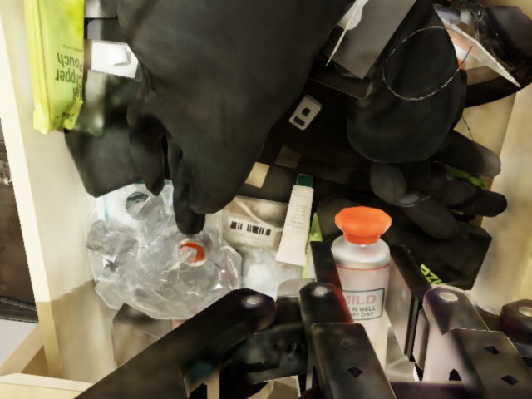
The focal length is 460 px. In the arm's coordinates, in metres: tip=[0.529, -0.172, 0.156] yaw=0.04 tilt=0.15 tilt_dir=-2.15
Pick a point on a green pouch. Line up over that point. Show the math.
Green pouch: pixel (48, 46)
Spot straight below the gripper: (342, 148)
Error right in the picture: about -0.180 m
Error up in the picture: about 0.060 m
Picture right, in the arm's axes = (cos(yaw), sin(yaw)) = (cos(0.04), sin(0.04)) = (0.999, 0.040)
Picture up, in the arm's axes = (-sin(yaw), cos(yaw)) = (-0.040, 0.999)
Move = error right * picture right + error up * picture up = -0.180 * (0.999, 0.040) + 0.060 * (-0.040, 0.999) = (-0.182, 0.053) m
Target = tip + move = (0.529, -0.172) + (-0.182, 0.053) = (0.347, -0.119) m
Distance to move = sqrt((-0.182)^2 + 0.053^2) = 0.190 m
Lined up to begin with (within 0.02 m)? 0.190 >= 0.02, so no
